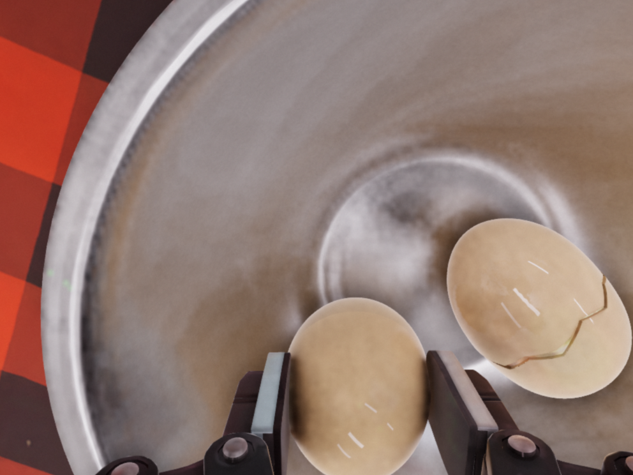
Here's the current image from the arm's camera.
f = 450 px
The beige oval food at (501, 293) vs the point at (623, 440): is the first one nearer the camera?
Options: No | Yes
Yes
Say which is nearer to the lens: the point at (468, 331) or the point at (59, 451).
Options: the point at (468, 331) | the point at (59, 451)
the point at (468, 331)
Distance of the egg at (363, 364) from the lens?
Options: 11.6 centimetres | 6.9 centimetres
11.6 centimetres
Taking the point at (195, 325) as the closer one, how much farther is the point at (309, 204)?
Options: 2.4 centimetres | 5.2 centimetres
2.4 centimetres
